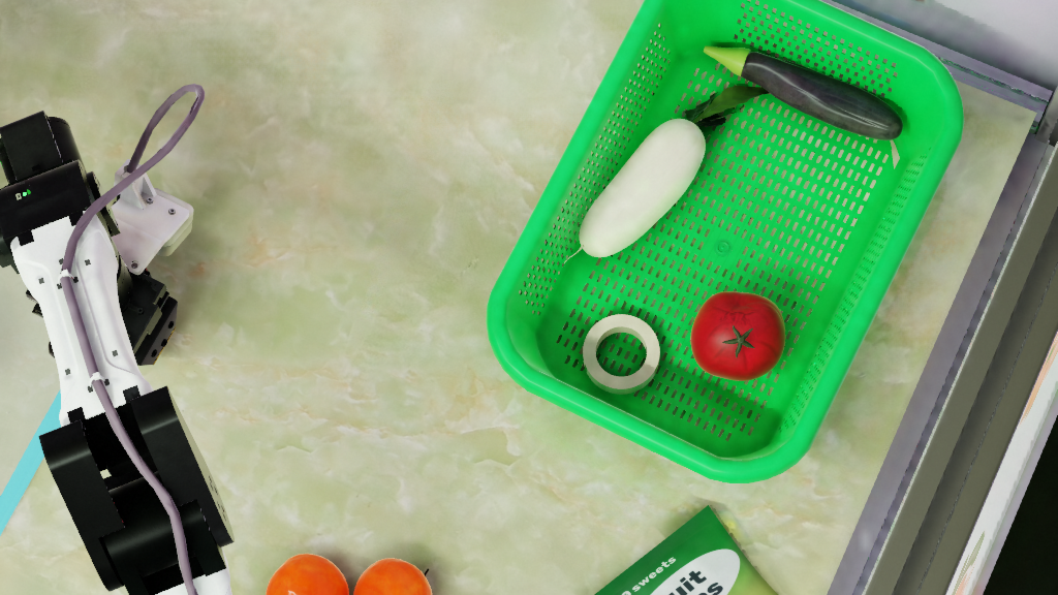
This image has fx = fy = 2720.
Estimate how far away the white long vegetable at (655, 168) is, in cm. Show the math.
Actual size ≈ 5.0 cm
Opposite edges: (635, 151), (683, 193)
Apparent size = √((683 - 635)² + (193 - 151)²) = 64 px
Distance from the camera = focal length × actual size / apparent size = 2720 × 5.0 / 64 = 212.5 cm
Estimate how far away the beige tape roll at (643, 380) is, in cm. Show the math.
Actual size ≈ 6.3 cm
Opposite edges: (621, 314), (621, 394)
Apparent size = 394 - 314 = 80 px
Distance from the camera = focal length × actual size / apparent size = 2720 × 6.3 / 80 = 214.2 cm
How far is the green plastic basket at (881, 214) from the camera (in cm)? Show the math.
Actual size ≈ 37.7 cm
Opposite edges: (618, 435), (829, 4)
Apparent size = √((829 - 618)² + (435 - 4)²) = 480 px
Distance from the camera = focal length × actual size / apparent size = 2720 × 37.7 / 480 = 213.6 cm
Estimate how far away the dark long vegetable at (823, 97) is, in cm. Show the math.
Actual size ≈ 17.3 cm
Opposite edges: (703, 49), (902, 129)
Apparent size = √((902 - 703)² + (129 - 49)²) = 214 px
Distance from the camera = focal length × actual size / apparent size = 2720 × 17.3 / 214 = 219.9 cm
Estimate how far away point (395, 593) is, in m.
2.036
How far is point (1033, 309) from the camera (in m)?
1.120
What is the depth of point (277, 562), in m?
2.107
